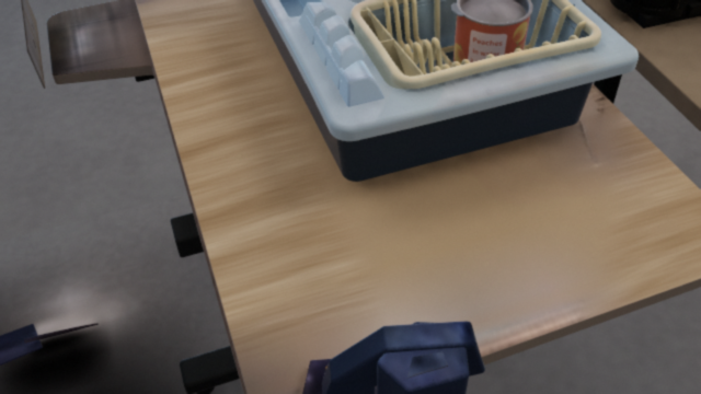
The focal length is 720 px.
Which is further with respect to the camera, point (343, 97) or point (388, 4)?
point (388, 4)

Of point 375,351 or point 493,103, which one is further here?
point 493,103

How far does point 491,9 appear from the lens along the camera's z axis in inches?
25.04

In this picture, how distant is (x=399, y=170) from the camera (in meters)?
0.618

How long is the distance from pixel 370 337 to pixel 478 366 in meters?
0.068

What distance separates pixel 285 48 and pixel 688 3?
469mm

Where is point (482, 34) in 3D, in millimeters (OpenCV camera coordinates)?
(112, -138, 614)

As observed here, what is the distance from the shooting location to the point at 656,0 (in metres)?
0.807

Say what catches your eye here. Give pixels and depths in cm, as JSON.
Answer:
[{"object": "light blue toy sink", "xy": [357, 123], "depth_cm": 53.8}, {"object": "yellow dish rack", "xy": [367, 30], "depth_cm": 61.0}]

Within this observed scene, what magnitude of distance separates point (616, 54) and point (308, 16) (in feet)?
0.845

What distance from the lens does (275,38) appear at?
0.745 meters

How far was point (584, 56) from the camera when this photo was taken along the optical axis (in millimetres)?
592

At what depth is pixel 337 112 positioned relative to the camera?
0.548 metres

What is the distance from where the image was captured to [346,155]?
0.589 m

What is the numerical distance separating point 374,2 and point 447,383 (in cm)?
36.6

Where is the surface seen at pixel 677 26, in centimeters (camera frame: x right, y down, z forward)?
(37.1, -19.3, 82.2)

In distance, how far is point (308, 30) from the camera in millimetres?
620
